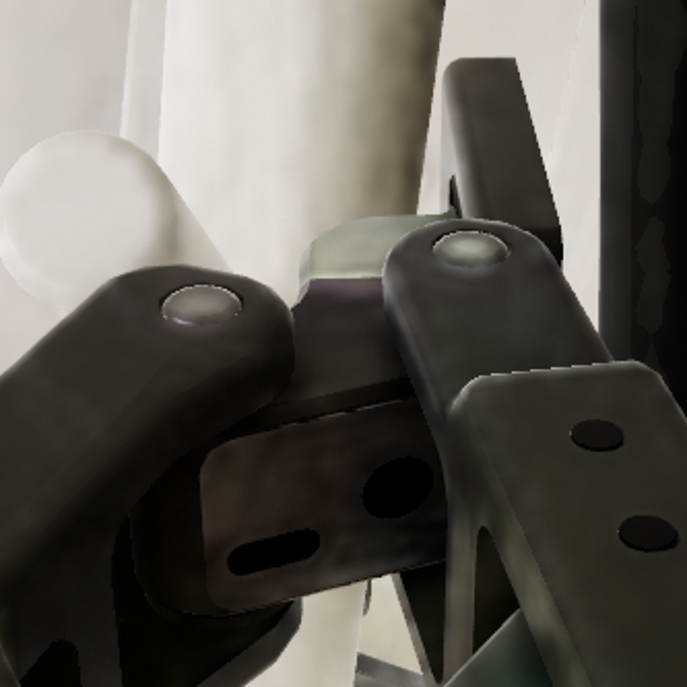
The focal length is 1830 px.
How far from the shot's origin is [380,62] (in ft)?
0.827

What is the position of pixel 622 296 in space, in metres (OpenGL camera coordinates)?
(0.053, 0.009, -0.345)

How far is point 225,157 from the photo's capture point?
25.8cm

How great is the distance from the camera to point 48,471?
103mm

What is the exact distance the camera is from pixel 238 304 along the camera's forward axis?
0.390 ft

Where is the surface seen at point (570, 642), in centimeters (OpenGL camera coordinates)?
(1.1, -1.4, -8.4)

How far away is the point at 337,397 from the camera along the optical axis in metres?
0.120

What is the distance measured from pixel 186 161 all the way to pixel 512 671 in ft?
0.591

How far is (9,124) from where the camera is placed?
1661mm

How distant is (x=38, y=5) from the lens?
1.613m

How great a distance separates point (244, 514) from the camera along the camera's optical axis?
121mm

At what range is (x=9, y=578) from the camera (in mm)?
96

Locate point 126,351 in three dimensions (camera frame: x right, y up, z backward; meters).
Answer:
(-0.013, -0.001, -0.114)
